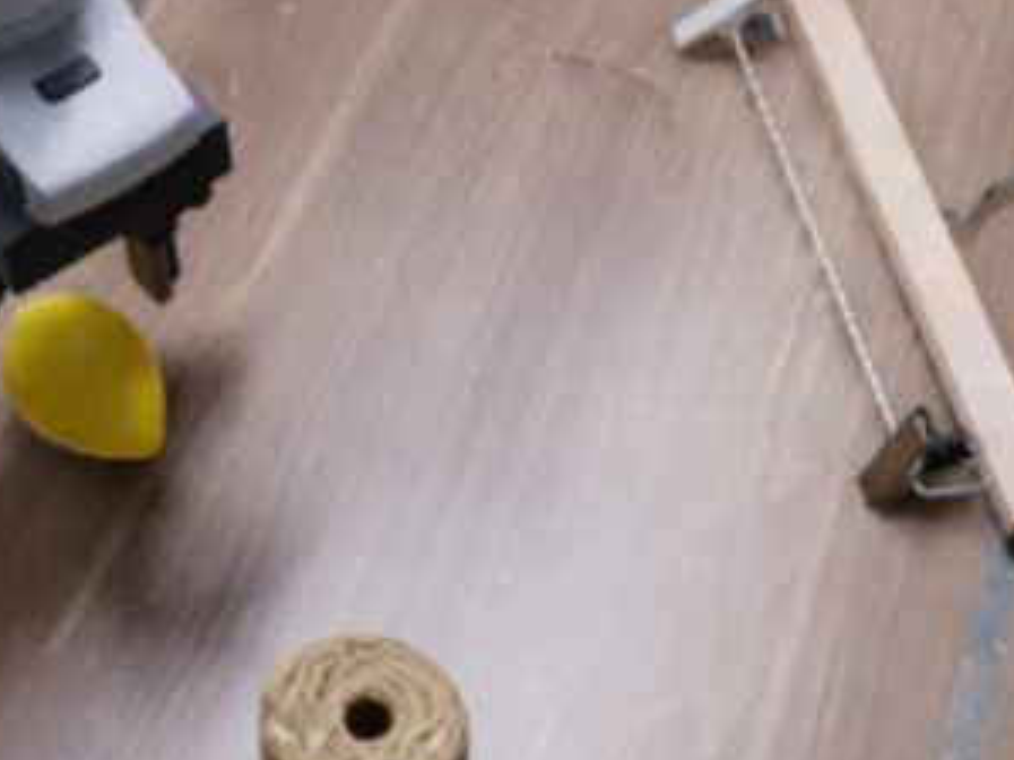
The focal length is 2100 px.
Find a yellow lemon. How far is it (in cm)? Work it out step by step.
Position in the image: (66, 354)
Opposite edges: (0, 374), (158, 374)
Apparent size = 158 − 0 = 158 px
Physical size ≈ 6.4 cm
Distance = focal length × physical size ÷ apparent size = 2100 × 6.4 ÷ 158 = 85.1 cm
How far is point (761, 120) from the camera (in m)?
1.01
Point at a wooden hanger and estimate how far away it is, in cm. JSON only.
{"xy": [988, 425], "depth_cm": 90.2}
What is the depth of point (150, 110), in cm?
68.5
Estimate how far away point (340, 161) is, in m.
0.98
